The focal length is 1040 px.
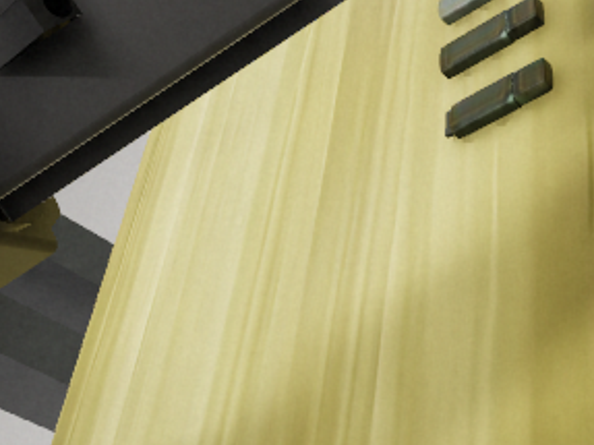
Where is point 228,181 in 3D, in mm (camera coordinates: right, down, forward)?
(-40, -25, 630)

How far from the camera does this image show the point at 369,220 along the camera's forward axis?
506 mm

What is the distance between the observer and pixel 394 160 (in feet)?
1.690

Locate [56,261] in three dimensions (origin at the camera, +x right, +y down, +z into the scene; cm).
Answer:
(-19.4, 3.1, 88.2)

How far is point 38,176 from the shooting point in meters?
0.274

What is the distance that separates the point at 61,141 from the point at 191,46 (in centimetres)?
4.0

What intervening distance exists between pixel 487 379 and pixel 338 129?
0.684 feet

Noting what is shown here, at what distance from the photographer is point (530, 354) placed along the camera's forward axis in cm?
38.8

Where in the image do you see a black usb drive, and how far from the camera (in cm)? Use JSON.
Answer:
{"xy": [460, 116], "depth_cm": 47.8}

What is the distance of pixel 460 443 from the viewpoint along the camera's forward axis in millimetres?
394

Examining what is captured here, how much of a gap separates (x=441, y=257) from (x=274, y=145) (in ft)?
0.609

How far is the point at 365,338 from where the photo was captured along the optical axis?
0.465m

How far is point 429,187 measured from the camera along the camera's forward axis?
0.483m

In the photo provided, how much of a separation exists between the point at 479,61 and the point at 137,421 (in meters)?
0.259

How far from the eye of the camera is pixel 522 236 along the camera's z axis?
16.60 inches
